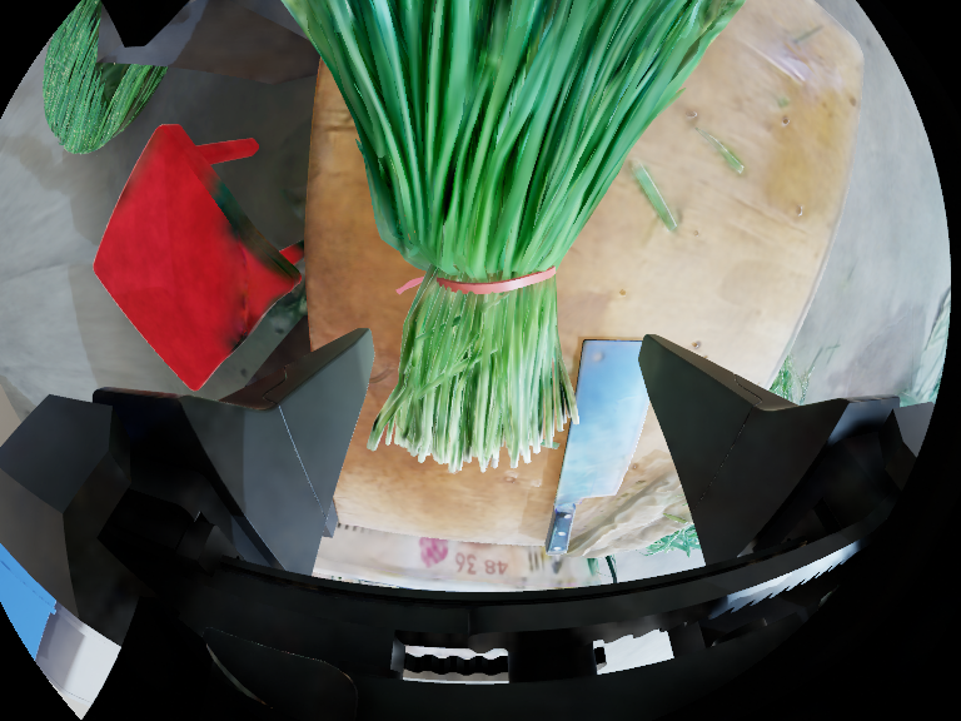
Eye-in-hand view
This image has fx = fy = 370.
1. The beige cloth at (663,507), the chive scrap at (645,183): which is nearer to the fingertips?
the chive scrap
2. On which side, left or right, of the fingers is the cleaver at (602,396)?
right
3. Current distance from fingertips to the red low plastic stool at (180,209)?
about 17.5 in
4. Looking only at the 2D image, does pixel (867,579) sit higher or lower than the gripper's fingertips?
lower
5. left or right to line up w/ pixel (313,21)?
left
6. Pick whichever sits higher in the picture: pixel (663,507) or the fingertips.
the fingertips
